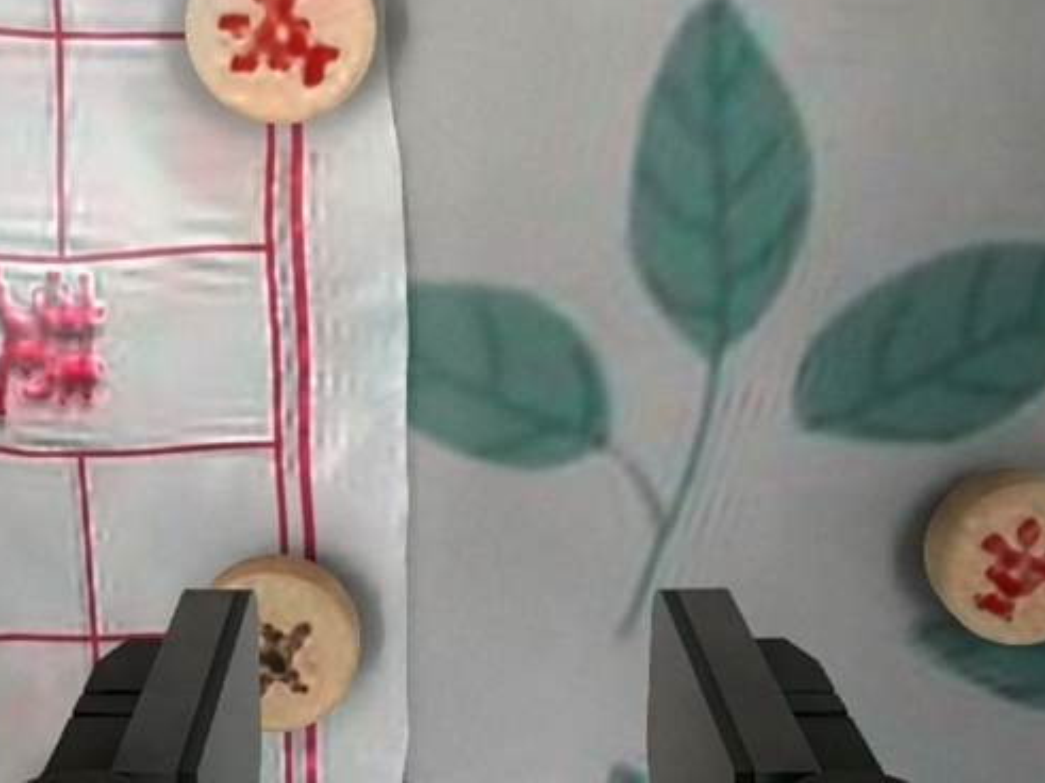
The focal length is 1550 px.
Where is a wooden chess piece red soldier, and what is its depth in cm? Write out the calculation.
Location: (286, 22)
Edges: (185, 27), (376, 27)
Size in the image = 376 - 185 = 191 px
Physical size ≈ 2.5 cm
Distance = focal length · physical size / size in the image = 1550 · 2.5 / 191 = 20.3 cm
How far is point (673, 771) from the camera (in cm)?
14.2
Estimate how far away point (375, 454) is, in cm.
22.4
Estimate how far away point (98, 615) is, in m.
0.229
